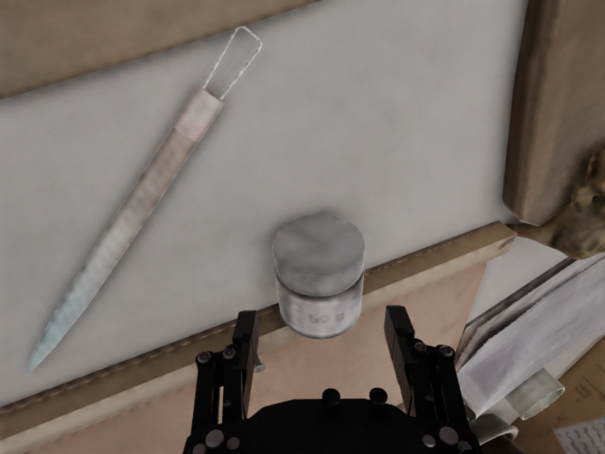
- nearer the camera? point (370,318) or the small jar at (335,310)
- the small jar at (335,310)
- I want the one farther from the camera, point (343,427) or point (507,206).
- point (507,206)
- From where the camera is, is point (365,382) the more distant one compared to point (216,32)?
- yes
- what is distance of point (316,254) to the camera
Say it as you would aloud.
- one hundred ninety-three millimetres
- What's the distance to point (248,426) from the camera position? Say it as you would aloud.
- one hundred twenty millimetres
